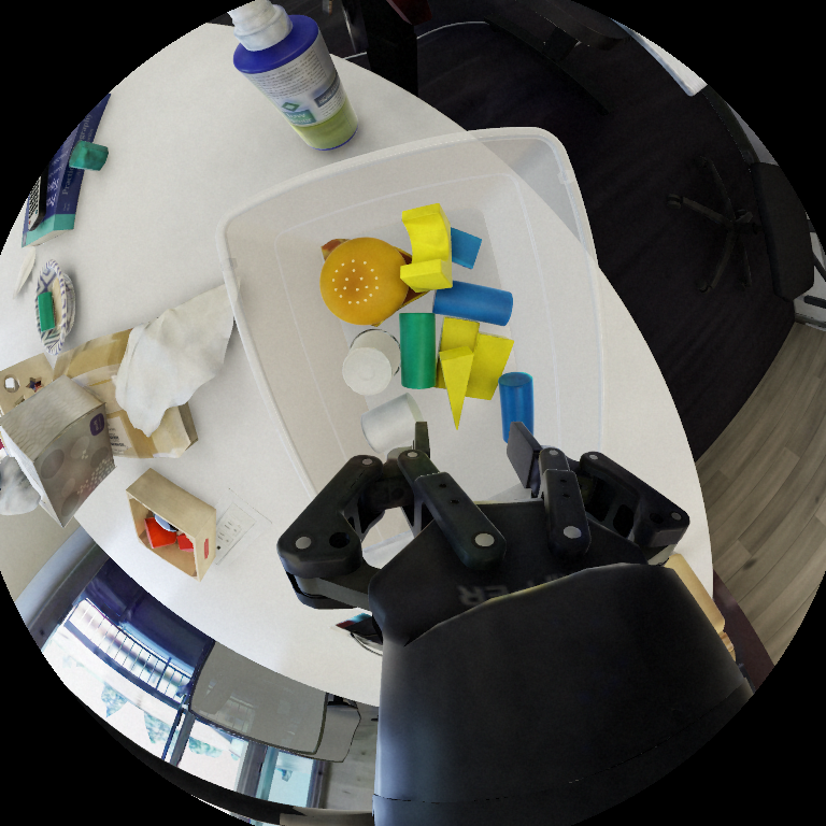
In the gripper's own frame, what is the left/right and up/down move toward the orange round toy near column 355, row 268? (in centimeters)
left 7.4; up 9.9
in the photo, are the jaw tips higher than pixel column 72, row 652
yes
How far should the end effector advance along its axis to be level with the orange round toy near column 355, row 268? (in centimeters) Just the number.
7.6
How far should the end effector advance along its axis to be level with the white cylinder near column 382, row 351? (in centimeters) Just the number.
6.2
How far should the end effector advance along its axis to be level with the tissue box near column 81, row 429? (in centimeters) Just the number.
2.0
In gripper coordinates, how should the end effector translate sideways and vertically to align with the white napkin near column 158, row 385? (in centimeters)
left 27.8; up 1.8
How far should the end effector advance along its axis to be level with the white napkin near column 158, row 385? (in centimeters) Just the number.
6.1
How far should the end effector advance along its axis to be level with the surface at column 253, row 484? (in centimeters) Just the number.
12.1
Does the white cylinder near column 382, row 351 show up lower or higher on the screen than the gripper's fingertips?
higher
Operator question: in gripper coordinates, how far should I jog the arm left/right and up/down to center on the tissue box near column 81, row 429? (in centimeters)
left 40.8; down 1.5
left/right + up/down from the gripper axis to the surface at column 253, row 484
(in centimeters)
left 22.7; down 12.8
